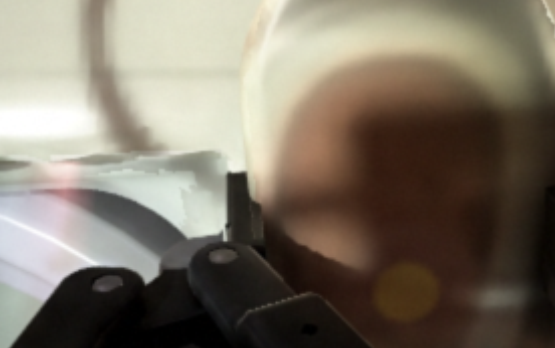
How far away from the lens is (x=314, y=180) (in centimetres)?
14.6

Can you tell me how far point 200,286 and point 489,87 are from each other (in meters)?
0.068

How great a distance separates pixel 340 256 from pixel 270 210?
0.056 ft

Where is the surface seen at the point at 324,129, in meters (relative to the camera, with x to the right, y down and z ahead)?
(0.009, -0.009, 0.143)

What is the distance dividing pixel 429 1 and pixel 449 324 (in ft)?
0.216

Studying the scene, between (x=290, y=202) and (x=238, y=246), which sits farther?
(x=290, y=202)

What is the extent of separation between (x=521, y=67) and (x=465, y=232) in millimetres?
34

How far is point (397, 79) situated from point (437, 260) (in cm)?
3.8

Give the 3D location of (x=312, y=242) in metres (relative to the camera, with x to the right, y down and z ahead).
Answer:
(0.007, 0.014, 0.149)

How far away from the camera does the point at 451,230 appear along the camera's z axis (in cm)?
15.0

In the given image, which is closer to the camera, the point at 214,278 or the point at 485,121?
the point at 214,278

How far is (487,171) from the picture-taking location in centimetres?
14.7

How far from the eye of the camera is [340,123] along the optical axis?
0.143 meters

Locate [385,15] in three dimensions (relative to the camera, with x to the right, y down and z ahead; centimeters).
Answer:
(2.0, -3.0, 13.9)

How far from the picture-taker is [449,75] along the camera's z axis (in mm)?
142

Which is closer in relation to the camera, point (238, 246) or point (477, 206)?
point (238, 246)

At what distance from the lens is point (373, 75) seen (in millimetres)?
141

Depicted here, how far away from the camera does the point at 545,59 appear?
0.142 metres

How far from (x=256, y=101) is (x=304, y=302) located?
0.168 feet

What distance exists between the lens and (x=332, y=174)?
14.6 centimetres

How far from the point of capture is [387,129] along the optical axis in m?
0.144
